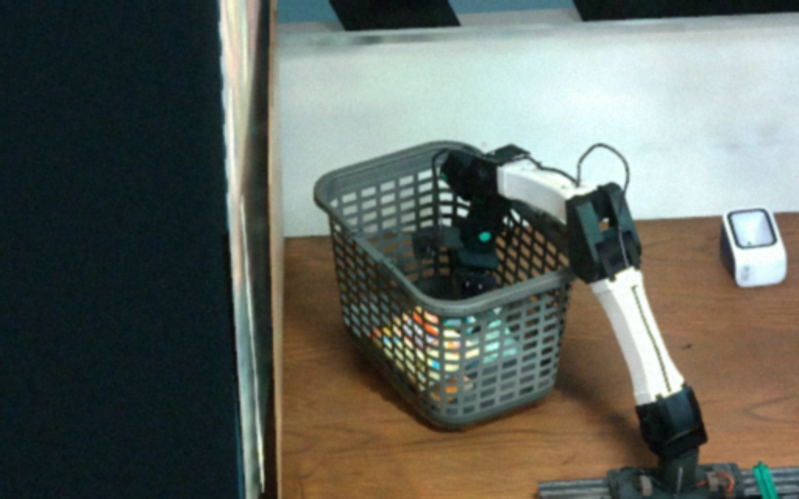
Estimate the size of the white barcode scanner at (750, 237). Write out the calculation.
Actual span ≈ 13.7 cm
Edge pixels: (747, 207), (756, 285)
Span in pixels = √((756 - 747)² + (285 - 207)²) = 79 px
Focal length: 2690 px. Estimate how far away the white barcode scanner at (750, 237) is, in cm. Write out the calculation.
Depth = focal length × actual span / span in pixels = 2690 × 13.7 / 79 = 466.5 cm
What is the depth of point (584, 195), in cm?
395.6
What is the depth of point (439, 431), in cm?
417.8
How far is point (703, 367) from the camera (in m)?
4.32
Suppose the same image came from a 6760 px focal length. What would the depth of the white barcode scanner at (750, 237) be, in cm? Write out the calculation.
Depth = focal length × actual span / span in pixels = 6760 × 13.7 / 79 = 1172.3 cm
